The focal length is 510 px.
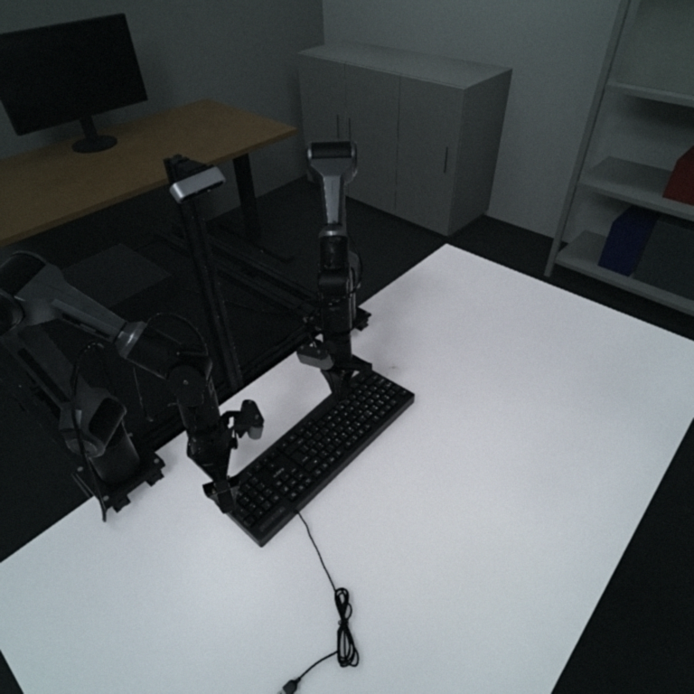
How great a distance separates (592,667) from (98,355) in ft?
5.032

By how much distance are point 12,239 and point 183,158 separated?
51.38 inches

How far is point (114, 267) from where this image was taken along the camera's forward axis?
1.407m

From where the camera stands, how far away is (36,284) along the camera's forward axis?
66.7 centimetres

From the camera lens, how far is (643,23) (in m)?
1.948

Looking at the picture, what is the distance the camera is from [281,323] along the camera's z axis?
4.317ft

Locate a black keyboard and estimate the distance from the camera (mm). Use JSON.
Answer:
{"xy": [304, 443], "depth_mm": 1007}

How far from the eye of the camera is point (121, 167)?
2151mm

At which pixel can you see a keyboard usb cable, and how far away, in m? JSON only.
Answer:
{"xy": [292, 683], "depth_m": 0.714}

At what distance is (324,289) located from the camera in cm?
94.9

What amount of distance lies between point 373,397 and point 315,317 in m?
0.299

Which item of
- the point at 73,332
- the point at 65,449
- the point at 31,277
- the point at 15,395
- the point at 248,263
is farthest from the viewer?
the point at 248,263

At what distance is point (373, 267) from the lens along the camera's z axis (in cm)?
284.9

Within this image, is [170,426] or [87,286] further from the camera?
[87,286]

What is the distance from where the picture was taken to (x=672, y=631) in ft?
4.723

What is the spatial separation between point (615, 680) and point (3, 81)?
287.2 cm

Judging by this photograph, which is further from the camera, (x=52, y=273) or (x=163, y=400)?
(x=163, y=400)

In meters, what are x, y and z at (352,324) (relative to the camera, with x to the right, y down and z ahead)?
(0.014, -0.055, 1.255)

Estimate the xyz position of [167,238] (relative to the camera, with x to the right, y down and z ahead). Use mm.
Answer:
(-568, -345, 1610)
